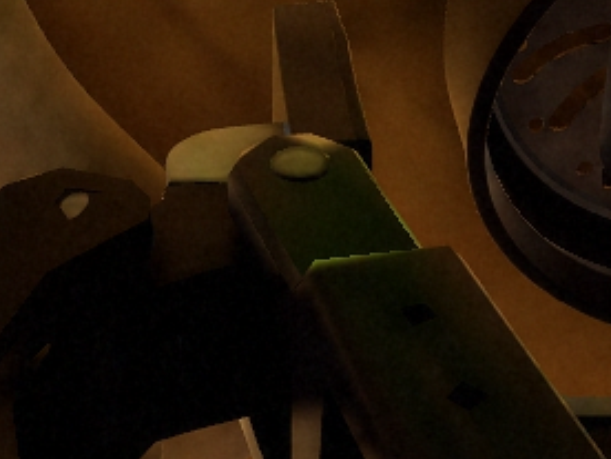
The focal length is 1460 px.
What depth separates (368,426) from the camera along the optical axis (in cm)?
9.2

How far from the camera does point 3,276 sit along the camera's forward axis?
10.9cm

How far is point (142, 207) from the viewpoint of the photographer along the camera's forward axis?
0.118m

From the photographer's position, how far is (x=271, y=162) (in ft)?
0.409

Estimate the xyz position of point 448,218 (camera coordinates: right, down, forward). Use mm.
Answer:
(20, -2, 210)

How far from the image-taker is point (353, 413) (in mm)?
95

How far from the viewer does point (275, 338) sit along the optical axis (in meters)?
0.126

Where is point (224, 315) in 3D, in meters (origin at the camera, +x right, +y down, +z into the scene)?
(-0.007, 0.007, 0.123)

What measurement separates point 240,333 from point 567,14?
75 mm

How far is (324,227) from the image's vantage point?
11.6 cm

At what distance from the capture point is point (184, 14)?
0.598ft

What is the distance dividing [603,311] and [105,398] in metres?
0.089

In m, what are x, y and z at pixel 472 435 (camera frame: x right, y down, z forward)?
(0.010, 0.012, 0.088)

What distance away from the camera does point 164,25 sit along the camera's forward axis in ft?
0.600
